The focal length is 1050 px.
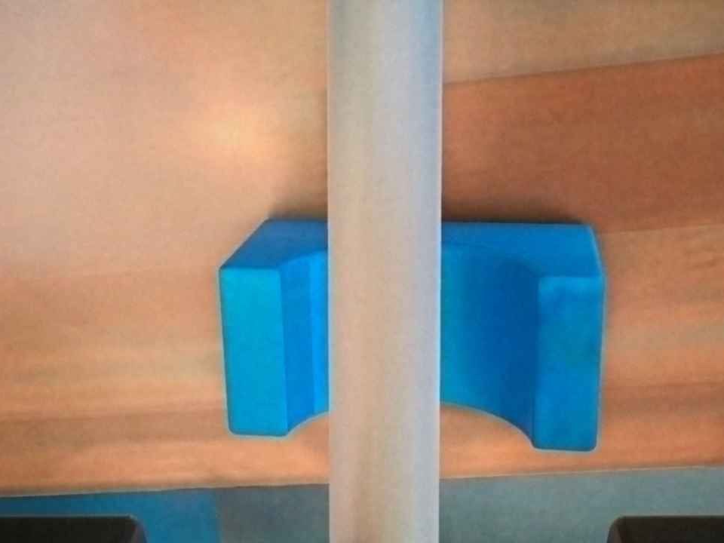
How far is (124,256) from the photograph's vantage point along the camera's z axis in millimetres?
208

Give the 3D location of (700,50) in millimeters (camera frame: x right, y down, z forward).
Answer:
(58, -38, 180)

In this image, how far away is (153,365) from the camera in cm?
21.4

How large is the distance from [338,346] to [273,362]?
39 millimetres

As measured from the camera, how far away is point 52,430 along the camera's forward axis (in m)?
0.223

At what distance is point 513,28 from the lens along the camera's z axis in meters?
0.184

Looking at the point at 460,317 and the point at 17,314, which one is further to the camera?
the point at 17,314

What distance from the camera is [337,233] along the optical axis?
5.34 inches

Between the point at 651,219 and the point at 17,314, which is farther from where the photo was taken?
the point at 17,314

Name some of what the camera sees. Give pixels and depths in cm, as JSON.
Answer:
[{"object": "pale wooden stick", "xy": [391, 335], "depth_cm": 13.4}]

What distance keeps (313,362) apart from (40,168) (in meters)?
0.069

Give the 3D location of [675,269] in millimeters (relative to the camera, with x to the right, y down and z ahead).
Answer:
(58, 0, 192)

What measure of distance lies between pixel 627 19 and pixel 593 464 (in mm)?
85

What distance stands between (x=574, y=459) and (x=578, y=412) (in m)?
0.041

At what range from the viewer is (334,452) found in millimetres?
140

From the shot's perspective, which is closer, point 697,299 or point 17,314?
point 697,299

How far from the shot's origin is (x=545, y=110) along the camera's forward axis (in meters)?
0.187

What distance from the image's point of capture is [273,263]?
0.563 feet
